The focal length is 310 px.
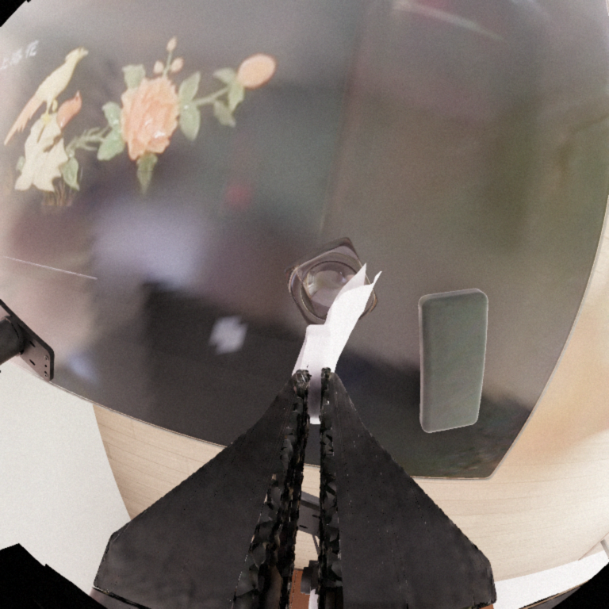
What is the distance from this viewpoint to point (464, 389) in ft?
0.929

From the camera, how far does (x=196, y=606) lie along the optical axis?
0.072 feet

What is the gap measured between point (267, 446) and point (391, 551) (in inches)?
1.23

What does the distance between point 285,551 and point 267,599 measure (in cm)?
2.3

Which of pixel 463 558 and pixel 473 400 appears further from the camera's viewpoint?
pixel 473 400

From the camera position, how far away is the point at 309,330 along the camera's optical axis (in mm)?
106

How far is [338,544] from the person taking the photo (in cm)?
3.3

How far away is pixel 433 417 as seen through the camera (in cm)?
29.7

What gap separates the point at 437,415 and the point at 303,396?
27.3 cm

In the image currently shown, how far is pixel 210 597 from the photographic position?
0.023 m

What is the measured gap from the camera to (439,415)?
0.295 metres

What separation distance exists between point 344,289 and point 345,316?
0.044ft

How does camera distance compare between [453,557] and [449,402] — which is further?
[449,402]

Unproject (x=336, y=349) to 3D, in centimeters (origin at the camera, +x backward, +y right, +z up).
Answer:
(-14.7, 1.5, -2.1)

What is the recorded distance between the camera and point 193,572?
2.6 centimetres

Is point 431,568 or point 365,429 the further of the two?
point 365,429

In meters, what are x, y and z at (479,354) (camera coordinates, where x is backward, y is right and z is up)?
(-0.269, 0.169, -0.049)
